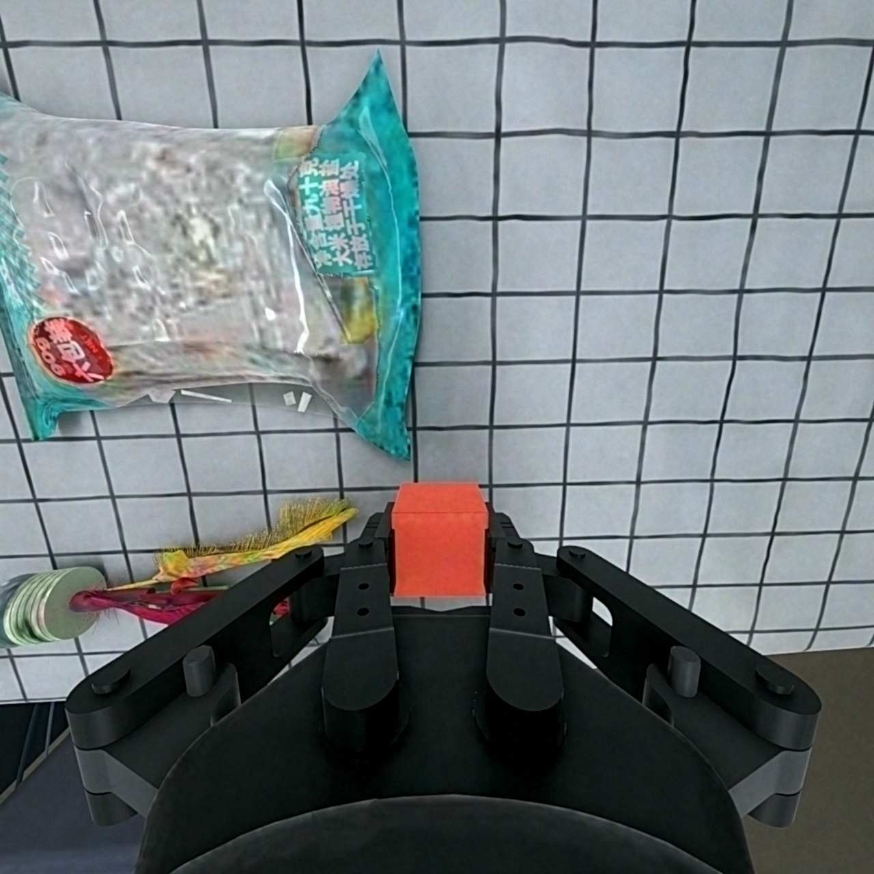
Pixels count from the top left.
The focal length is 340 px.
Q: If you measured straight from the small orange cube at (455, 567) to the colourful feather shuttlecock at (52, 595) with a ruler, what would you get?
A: It comes to 23.1 centimeters.
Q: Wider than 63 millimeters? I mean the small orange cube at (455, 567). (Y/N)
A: N
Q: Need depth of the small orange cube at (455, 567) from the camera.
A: It's about 12.8 centimeters away.
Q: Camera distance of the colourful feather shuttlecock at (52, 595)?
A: 18.7 centimeters from the camera.
